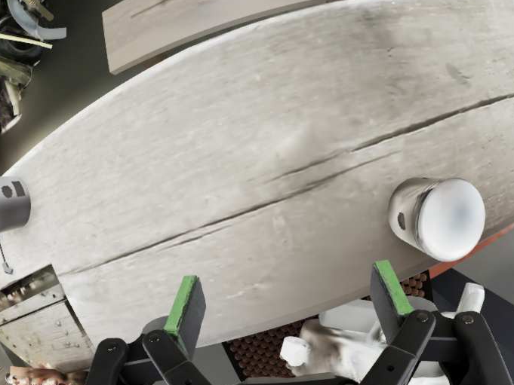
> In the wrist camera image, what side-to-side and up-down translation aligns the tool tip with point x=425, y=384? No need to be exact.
right 0.21 m; down 0.29 m
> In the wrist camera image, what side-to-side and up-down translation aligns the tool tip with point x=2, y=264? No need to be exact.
left 0.39 m; down 0.10 m
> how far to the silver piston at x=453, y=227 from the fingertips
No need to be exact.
0.14 m
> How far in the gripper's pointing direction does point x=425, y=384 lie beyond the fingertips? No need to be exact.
0.07 m
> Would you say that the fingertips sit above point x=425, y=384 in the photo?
yes
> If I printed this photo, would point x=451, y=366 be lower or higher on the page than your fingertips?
lower
